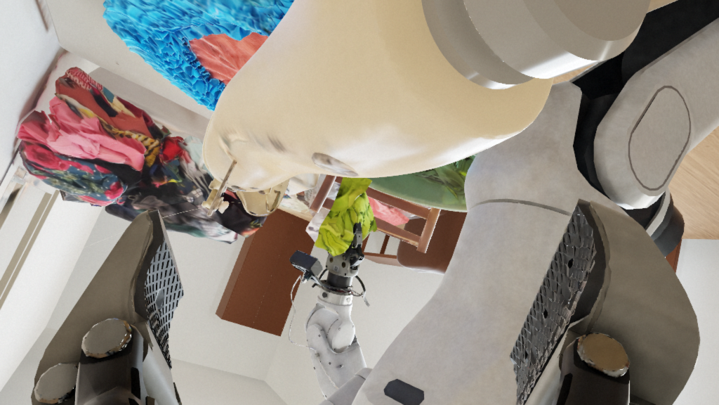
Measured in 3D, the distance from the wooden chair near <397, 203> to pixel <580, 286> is 136.9 centimetres.
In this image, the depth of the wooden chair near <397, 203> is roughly 145.6 centimetres.
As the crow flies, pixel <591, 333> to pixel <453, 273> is 54.3 centimetres.
